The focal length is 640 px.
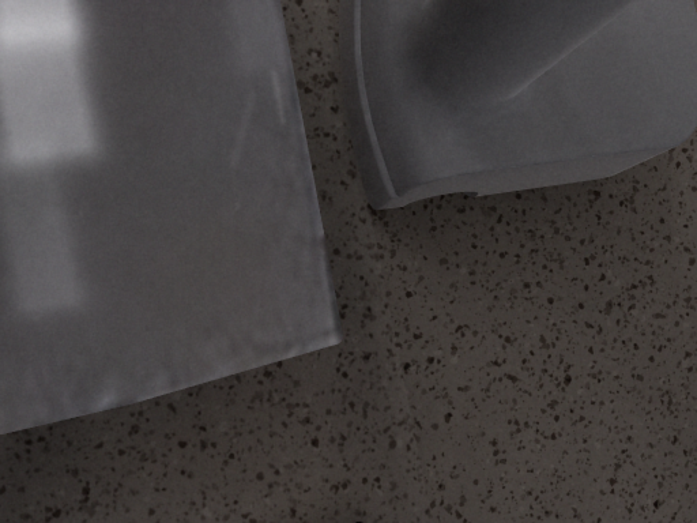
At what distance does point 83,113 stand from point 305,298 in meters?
0.123

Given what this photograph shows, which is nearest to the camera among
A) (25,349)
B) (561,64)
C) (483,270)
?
(25,349)

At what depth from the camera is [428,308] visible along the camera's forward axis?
3.921 ft

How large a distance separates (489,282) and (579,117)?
38.0 centimetres

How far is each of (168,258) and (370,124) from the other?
77.6 cm

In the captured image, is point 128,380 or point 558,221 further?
point 558,221

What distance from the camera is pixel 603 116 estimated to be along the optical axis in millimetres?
951

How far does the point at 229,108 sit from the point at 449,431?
3.330 ft

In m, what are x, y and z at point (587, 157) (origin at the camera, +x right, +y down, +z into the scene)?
(0.352, -0.154, 0.948)

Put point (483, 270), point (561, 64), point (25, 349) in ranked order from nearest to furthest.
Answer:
1. point (25, 349)
2. point (561, 64)
3. point (483, 270)

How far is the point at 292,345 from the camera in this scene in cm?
28.5

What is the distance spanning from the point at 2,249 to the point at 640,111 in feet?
3.060

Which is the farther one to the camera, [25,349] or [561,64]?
[561,64]

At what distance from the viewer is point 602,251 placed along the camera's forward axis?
1.267m

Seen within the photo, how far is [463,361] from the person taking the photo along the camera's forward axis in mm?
1204

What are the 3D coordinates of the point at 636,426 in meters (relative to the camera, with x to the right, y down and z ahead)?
(0.566, 0.325, 1.265)

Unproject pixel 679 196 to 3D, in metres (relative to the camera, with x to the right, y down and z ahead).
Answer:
(0.673, -0.131, 1.305)

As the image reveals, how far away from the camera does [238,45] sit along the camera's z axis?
0.938 ft

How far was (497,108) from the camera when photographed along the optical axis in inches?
35.10

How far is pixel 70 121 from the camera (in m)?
0.271

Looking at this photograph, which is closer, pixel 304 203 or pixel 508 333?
pixel 304 203

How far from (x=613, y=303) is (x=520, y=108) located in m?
0.536

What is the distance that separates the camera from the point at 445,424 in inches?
46.93
